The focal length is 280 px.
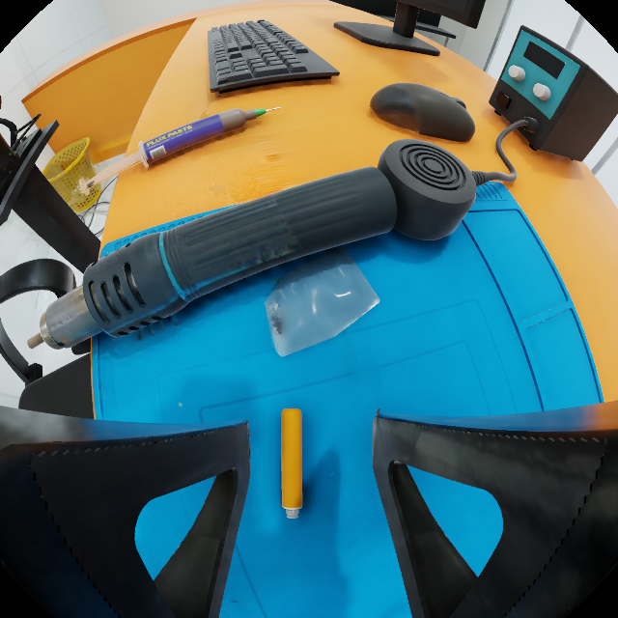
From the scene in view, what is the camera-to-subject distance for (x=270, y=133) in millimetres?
184

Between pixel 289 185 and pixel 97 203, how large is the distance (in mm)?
1500

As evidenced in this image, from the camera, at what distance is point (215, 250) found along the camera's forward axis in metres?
0.101

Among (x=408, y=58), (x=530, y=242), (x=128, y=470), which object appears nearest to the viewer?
(x=128, y=470)

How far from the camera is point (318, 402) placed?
0.367 feet

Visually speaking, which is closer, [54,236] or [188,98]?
[188,98]

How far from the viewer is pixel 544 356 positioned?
119 millimetres

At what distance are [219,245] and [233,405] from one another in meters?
0.066

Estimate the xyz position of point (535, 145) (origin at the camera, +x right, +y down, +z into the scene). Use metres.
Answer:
(0.255, -0.184, 0.197)

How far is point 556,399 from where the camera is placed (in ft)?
0.360

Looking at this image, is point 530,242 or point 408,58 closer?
point 530,242

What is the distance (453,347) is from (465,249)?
6.3cm

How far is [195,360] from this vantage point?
11.7 cm

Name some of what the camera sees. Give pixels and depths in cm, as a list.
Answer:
- black mouse (449, 119): 17.2 cm
- hot air gun handpiece (286, 226): 10.6 cm
- orange cylinder (289, 428): 10.0 cm
- black keyboard (258, 64): 21.2 cm
- translucent small bag (325, 281): 12.8 cm
- hot air rework station (568, 135): 17.2 cm

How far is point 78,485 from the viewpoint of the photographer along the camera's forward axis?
1.3 centimetres

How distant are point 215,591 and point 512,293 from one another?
7.29 inches

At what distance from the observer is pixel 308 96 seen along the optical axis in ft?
0.698

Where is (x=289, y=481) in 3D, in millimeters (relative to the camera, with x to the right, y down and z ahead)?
(-8, 66, 92)
